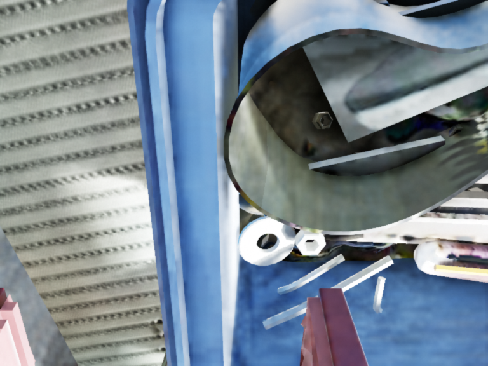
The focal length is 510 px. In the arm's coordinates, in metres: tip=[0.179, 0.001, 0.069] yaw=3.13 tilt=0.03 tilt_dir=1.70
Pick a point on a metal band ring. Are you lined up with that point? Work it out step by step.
Metal band ring: pixel (369, 203)
Going straight down, the gripper lands at: (184, 221)
Offset right in the image ≈ 0.054 m
Offset up in the image ≈ -0.020 m (measured parallel to the ground, though from here the point appears above the landing spot)
Image right, in the arm's axes = (cos(yaw), sin(yaw)) = (cos(3.13), sin(3.13)) = (-1.000, 0.012)
Image up, in the arm's axes = (-sin(yaw), cos(yaw)) = (-0.012, -1.000)
Move = offset right × image right + offset up × image up = 0.054 × (-1.000, 0.012) + (-0.020) × (-0.012, -1.000) = (-0.054, 0.021) m
Goal = tip + move = (0.179, 0.001) + (-0.054, 0.021) = (0.125, 0.022) m
Distance to move = √((-0.054)² + 0.021²) = 0.058 m
Lined up (within 0.02 m)? 0.058 ≥ 0.02, so no
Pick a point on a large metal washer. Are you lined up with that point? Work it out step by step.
Large metal washer: pixel (270, 257)
Going straight down, the gripper lands at: (184, 221)
Offset right in the image ≈ 0.024 m
Offset up in the image ≈ -0.056 m
Image right, in the arm's axes = (cos(yaw), sin(yaw)) = (cos(3.13), sin(3.13)) = (-1.000, 0.012)
Image up, in the arm's axes = (-sin(yaw), cos(yaw)) = (-0.012, -1.000)
Move = offset right × image right + offset up × image up = 0.024 × (-1.000, 0.012) + (-0.056) × (-0.012, -1.000) = (-0.023, 0.056) m
Goal = tip + move = (0.179, 0.001) + (-0.023, 0.056) = (0.156, 0.057) m
Distance to move = √((-0.023)² + 0.056²) = 0.061 m
Lined up (within 0.02 m)? 0.061 ≥ 0.02, so no
